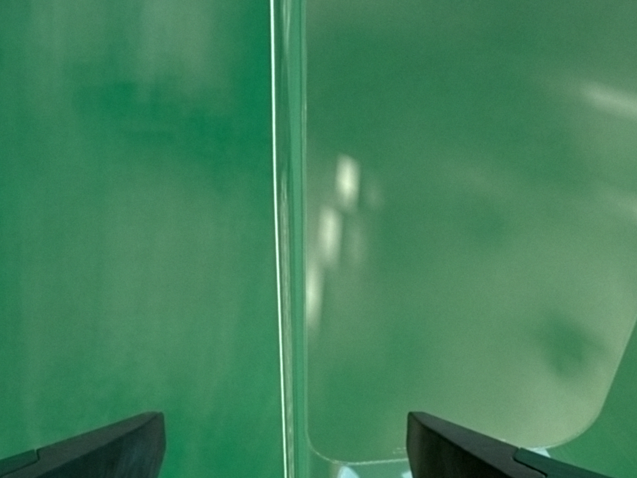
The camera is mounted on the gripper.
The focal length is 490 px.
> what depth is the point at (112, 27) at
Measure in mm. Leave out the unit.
144
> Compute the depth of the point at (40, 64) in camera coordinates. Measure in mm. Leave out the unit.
146
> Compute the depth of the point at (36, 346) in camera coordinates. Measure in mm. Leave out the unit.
192
